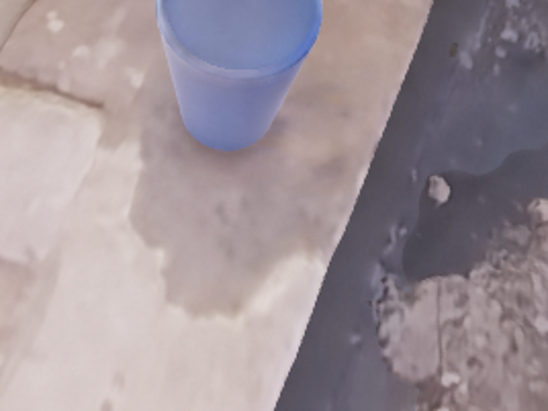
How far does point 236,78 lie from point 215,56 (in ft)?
0.046

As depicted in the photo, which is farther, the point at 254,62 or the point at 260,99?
the point at 260,99

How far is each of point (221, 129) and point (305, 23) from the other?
8.1 cm

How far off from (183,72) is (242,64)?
30mm

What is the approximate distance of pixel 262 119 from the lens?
325 millimetres

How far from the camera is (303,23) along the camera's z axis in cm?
27.3

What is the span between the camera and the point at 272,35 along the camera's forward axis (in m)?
0.269

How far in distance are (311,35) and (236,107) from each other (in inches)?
1.99

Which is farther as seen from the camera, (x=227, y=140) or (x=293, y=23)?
(x=227, y=140)

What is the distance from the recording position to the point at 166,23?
0.864ft

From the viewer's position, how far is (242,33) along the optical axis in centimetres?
26.7

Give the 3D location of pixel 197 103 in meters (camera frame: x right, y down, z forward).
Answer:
(-0.038, -0.051, 0.301)

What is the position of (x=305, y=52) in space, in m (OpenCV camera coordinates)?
(0.014, -0.068, 0.268)

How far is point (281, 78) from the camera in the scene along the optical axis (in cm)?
27.3

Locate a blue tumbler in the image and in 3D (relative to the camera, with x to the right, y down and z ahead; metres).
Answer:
[268,19], at (-0.002, -0.084, 0.271)

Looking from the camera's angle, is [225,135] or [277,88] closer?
[277,88]

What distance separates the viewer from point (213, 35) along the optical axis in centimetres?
26.5

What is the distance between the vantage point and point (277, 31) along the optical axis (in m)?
0.270
